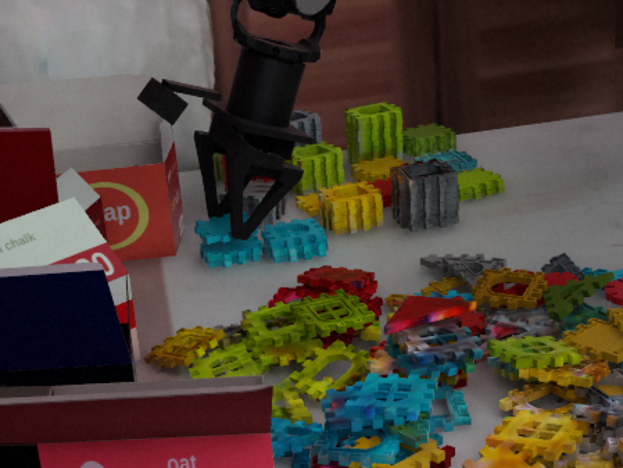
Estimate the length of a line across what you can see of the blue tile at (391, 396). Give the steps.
Physical span ≈ 5.2 cm
Edges: (349, 395), (434, 398)
Span in the image = √((434 − 349)² + (398 − 395)²) = 85 px
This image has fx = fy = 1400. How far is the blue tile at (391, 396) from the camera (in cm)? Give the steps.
Distance = focal length × physical span / span in the image = 1400 × 5.2 / 85 = 85.6 cm
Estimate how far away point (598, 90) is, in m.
2.284
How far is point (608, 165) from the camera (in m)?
1.356
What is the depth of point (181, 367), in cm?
106.0
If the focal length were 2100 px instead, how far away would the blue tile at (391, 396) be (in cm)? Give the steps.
Distance = focal length × physical span / span in the image = 2100 × 5.2 / 85 = 128.5 cm
